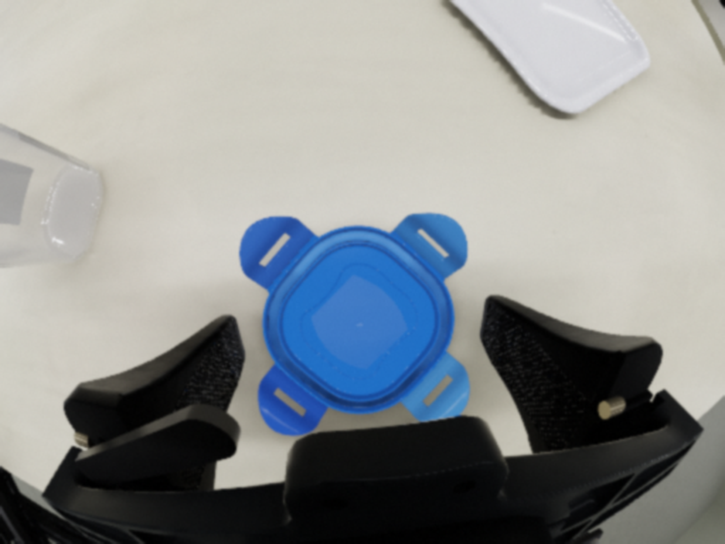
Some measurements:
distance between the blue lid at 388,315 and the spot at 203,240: 0.10 metres.
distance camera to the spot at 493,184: 0.15 metres.
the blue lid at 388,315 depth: 0.14 metres.
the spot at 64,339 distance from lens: 0.13 metres.
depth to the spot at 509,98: 0.15 metres.
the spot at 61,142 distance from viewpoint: 0.13 metres.
